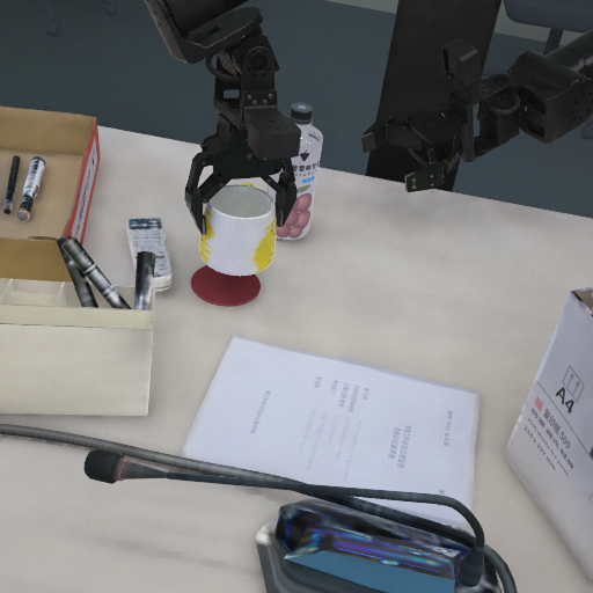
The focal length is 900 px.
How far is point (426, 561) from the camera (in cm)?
79.9
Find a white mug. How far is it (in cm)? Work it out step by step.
Position in the image: (247, 205)
Opposite edges: (238, 184), (238, 275)
Apparent size = 275 − 184 = 91 px
Real size ≈ 11.5 cm
Distance = focal length × real size ÷ apparent size = 900 × 11.5 ÷ 91 = 113.7 cm
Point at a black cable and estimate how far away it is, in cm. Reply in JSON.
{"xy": [9, 430], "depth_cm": 91.7}
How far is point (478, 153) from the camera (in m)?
1.30
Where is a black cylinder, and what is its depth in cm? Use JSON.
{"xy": [79, 255], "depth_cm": 101.8}
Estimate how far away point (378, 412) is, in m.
1.01
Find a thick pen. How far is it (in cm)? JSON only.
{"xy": [26, 204], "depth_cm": 123.0}
